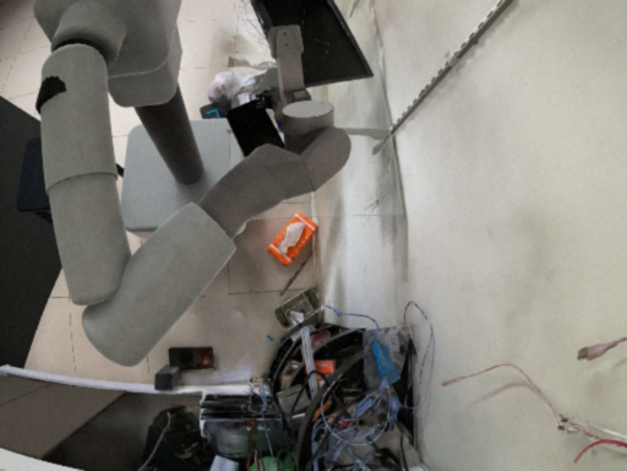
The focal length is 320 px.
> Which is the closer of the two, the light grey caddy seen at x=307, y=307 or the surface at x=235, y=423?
The surface at x=235, y=423.
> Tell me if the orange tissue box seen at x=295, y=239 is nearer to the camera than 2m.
Yes.
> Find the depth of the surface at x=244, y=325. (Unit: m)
Approx. 1.386m.
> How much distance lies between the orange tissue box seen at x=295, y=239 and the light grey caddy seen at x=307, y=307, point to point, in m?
Approx. 0.312m.
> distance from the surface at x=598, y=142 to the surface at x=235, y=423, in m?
Approx. 1.324m.
